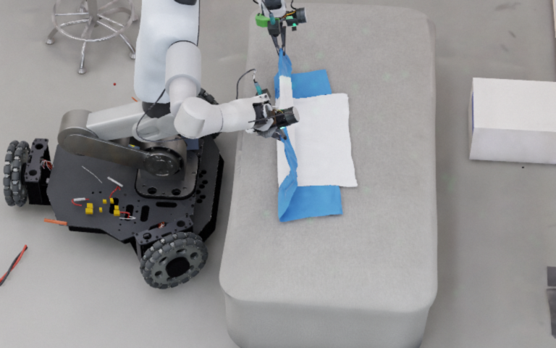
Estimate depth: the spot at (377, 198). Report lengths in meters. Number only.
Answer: 3.96
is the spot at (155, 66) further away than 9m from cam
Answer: No.
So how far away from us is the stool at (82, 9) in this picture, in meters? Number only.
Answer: 4.95
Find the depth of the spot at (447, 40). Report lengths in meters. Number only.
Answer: 4.88
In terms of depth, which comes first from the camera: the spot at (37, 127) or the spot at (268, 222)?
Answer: spot at (268, 222)
